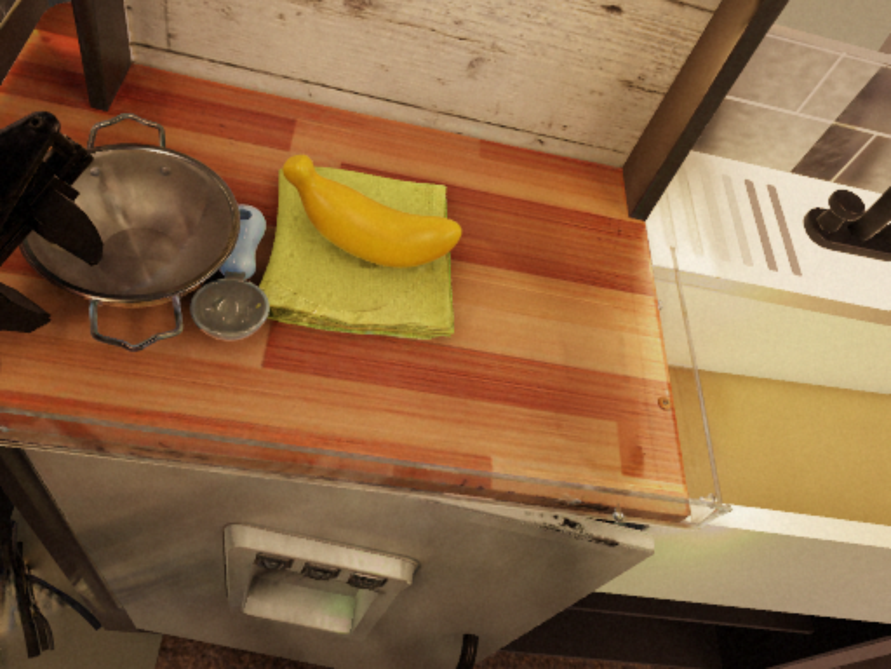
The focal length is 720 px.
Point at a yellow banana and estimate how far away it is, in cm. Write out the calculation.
Position in the image: (430, 241)
Edges: (297, 190), (443, 256)
Apparent size = √((443 - 297)² + (256 - 190)²) = 160 px
Physical size ≈ 8.0 cm
Depth = focal length × physical size / apparent size = 720 × 8.0 / 160 = 36.0 cm
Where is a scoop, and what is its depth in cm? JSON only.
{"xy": [232, 310], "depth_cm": 35.2}
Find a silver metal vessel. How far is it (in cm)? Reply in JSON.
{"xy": [185, 215], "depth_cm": 37.3}
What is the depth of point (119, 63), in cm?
41.1
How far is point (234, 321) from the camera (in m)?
0.350
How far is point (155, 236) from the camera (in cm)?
36.7
